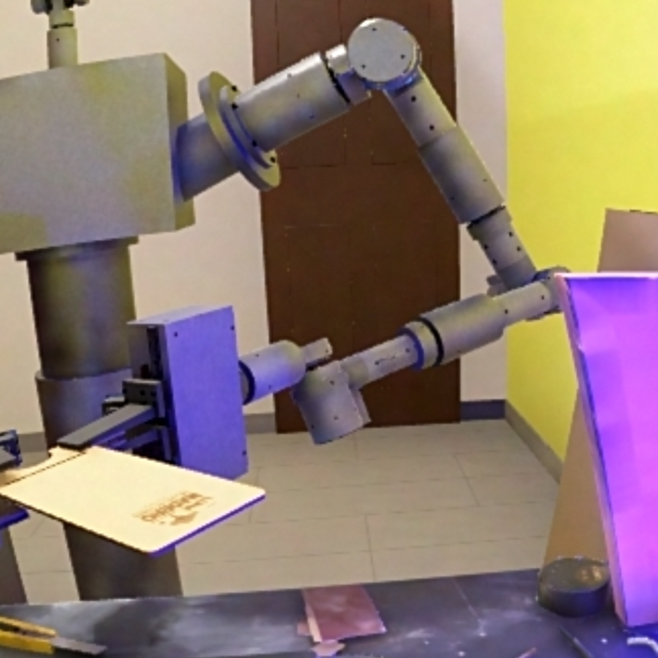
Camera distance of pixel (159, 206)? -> 873 mm
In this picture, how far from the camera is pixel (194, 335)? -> 592 mm
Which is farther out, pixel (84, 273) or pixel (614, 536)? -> pixel (84, 273)
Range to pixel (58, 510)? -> 408 mm
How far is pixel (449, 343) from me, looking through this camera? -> 812 mm
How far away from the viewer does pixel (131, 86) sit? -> 845 mm
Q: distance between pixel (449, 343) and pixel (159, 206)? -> 367 mm
